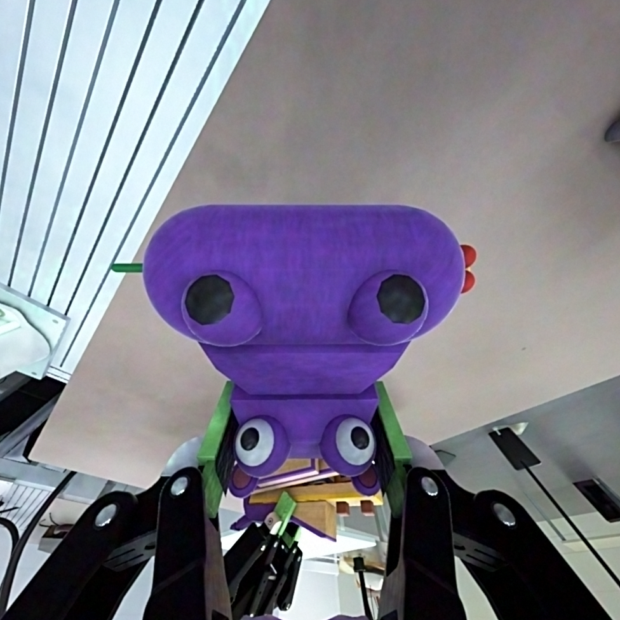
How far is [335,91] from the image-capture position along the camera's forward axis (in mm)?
143

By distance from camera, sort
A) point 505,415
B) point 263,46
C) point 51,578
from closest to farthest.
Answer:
point 51,578 < point 263,46 < point 505,415

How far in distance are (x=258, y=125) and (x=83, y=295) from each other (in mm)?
465

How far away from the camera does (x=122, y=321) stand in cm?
23.5

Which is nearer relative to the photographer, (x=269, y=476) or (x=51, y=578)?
(x=51, y=578)

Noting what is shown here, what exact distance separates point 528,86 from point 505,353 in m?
0.287

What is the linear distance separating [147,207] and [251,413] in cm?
36.7

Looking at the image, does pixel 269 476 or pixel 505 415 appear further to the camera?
pixel 505 415

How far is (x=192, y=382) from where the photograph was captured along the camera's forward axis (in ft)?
0.977

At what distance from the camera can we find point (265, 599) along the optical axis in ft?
0.726

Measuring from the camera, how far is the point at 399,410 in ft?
1.155

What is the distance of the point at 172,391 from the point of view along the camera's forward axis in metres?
0.307

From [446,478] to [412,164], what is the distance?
207 mm

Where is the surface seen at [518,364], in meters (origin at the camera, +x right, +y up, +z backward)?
(0.304, -0.082, -0.300)

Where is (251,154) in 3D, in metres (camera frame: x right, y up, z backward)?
(-0.048, 0.125, -0.158)

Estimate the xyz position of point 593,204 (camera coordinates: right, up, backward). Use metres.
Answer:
(0.256, 0.095, -0.190)

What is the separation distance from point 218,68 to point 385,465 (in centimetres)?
39.3

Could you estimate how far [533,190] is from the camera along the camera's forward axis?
0.181m

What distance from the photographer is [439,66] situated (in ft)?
0.457

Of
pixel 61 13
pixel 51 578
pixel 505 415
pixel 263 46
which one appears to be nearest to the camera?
pixel 51 578

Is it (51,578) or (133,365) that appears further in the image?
(133,365)

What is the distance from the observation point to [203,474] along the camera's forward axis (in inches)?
2.59

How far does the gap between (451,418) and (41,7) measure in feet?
2.512
